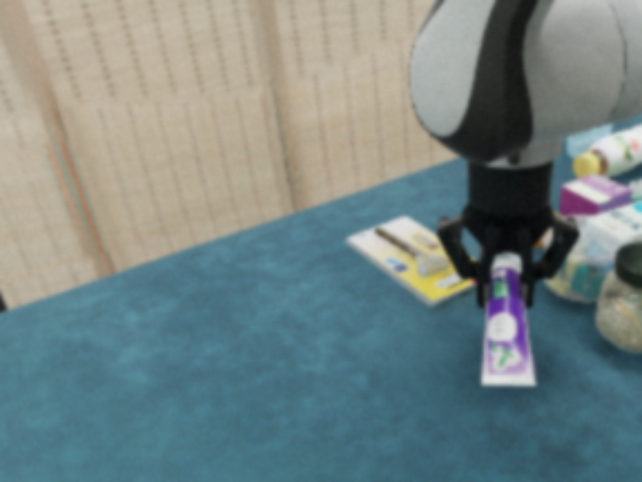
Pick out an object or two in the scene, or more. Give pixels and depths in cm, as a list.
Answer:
- razor pack (404, 257): 77.8 cm
- spice jar (631, 320): 55.1 cm
- white drink bottle (631, 152): 88.5 cm

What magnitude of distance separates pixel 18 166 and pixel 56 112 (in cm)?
10.6

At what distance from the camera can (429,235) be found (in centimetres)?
81.6

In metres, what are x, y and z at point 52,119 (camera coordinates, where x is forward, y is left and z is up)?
(1.095, 0.404, 0.188)

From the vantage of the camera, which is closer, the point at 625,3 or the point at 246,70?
the point at 625,3

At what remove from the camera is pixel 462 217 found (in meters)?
0.56

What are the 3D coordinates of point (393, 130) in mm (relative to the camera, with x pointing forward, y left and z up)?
(1456, -179, 253)

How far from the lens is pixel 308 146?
146.1 centimetres

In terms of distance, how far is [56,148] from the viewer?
43.91 inches

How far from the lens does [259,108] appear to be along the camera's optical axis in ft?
4.53

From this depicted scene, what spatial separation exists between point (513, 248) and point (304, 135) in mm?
939

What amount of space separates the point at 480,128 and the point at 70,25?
901 millimetres

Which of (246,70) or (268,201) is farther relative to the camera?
(268,201)

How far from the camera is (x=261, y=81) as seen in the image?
136.5 cm

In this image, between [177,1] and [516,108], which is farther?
[177,1]

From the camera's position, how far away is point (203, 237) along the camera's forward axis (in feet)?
4.51

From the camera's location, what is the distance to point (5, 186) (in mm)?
1124

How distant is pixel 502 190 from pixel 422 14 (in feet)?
3.07
